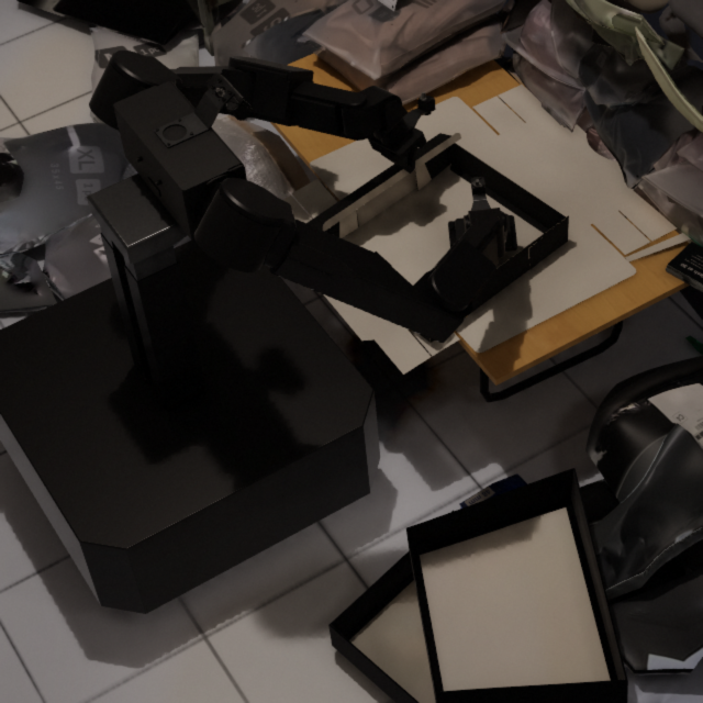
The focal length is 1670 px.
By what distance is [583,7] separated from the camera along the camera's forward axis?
313.7 centimetres

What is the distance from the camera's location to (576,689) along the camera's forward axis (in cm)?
274.9

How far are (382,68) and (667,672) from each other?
135.9cm

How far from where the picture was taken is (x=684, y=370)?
318.4cm

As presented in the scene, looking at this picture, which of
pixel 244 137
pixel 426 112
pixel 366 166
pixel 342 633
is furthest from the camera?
pixel 244 137

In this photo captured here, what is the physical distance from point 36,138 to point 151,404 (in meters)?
1.074

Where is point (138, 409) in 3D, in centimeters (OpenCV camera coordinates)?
(-39.4, 10.7, 309.1)

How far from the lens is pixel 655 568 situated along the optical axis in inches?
114.98

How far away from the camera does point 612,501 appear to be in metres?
3.091

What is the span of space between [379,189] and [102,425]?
69.6 centimetres

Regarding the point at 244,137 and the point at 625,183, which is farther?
the point at 244,137

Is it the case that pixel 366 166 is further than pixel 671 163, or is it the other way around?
pixel 366 166

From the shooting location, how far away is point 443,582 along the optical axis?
298.2 cm

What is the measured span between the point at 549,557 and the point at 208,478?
626 millimetres

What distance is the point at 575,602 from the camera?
291.6 centimetres

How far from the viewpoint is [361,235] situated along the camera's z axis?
3.270 metres

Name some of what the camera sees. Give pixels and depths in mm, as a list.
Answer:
- black tray (555,623): 2896 mm

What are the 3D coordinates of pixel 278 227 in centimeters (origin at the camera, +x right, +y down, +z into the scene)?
(-11.6, -19.6, 264.0)
